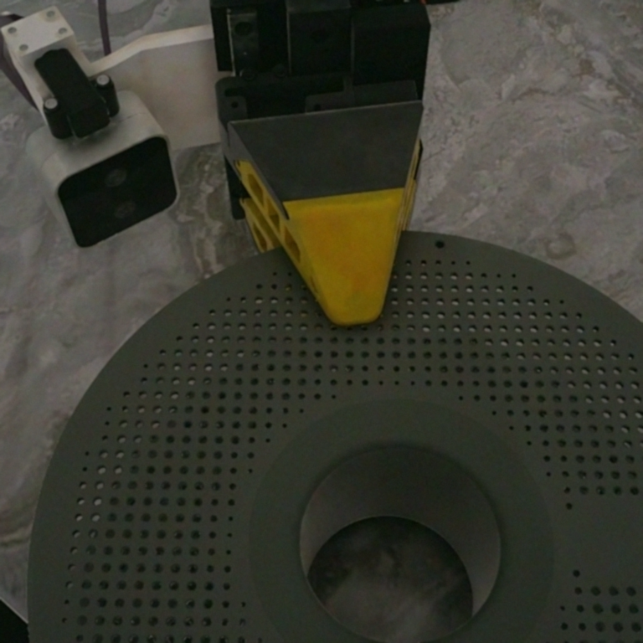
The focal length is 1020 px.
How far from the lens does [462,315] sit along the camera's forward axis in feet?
1.00

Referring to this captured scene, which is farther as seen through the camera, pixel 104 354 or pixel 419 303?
pixel 104 354

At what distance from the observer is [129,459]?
28.4 centimetres

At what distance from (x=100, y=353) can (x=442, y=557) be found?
145 millimetres

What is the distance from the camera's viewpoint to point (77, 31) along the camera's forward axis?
1.516ft

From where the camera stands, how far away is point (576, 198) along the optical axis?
1.365ft

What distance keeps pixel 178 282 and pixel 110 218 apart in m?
0.05

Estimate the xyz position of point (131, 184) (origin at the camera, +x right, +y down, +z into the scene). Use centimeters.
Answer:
(-6.4, -4.6, 34.0)

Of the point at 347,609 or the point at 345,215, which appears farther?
the point at 347,609

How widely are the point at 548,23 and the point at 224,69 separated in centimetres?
19.8

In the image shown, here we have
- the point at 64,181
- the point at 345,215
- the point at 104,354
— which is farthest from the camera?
the point at 104,354

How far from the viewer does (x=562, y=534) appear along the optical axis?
0.27 m

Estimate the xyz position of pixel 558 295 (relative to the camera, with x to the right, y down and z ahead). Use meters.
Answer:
(0.072, -0.008, 0.309)

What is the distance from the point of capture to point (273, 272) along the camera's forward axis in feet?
1.03

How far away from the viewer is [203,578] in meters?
0.27

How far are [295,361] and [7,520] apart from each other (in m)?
0.12

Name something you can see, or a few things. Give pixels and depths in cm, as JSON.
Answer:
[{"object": "dark grey round spool", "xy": [494, 512], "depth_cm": 27.9}]

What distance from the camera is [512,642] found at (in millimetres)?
259
